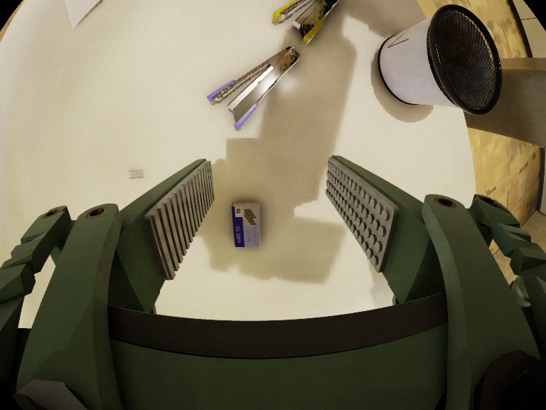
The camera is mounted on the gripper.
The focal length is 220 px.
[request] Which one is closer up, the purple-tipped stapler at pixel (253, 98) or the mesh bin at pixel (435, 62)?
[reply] That would be the mesh bin.
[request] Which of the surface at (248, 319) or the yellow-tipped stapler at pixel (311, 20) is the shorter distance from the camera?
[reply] The nearer one is the yellow-tipped stapler at pixel (311, 20).
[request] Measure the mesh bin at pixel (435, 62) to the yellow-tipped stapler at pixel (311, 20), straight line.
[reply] 116 millimeters or so.
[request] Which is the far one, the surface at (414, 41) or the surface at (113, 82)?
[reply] The surface at (113, 82) is further.
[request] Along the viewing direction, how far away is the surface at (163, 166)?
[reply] About 220 millimeters from the camera.
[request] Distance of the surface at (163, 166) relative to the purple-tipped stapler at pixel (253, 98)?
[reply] I get 121 millimeters.
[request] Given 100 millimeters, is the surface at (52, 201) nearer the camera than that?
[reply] No
